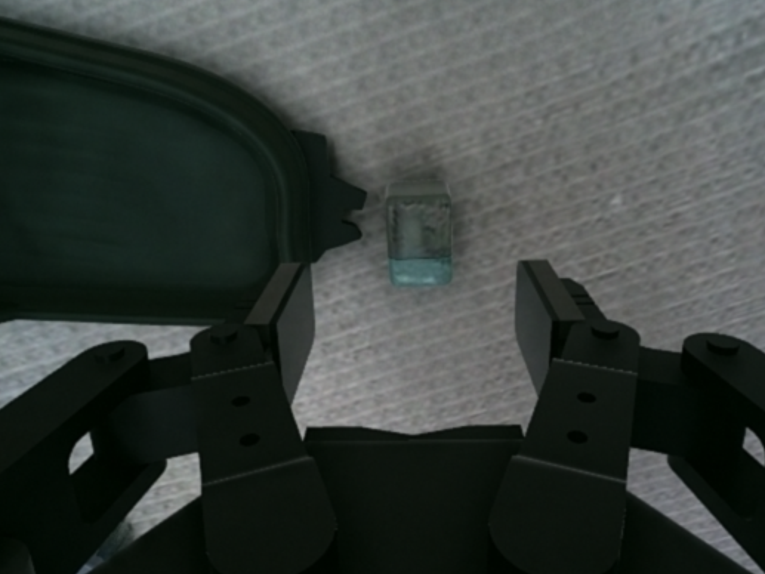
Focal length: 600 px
(1) sideways + vertical offset from gripper axis to point x=539, y=68
[inches]
Solution: 1.8 to the right / 2.1 up
(2) I'm the arm. In my wrist camera, how far is point x=329, y=83 above or below where I'm pointing (inches)?
Solution: 1.9 up
(3) Determine the left-right offset of point x=329, y=83 from the fingertips. [inches]
Solution: 1.2 to the left
(4) how far forward along the tool axis is the small rounded block at x=404, y=275 relative to the finger tips
[inches] Just the number.
Solution: 2.5
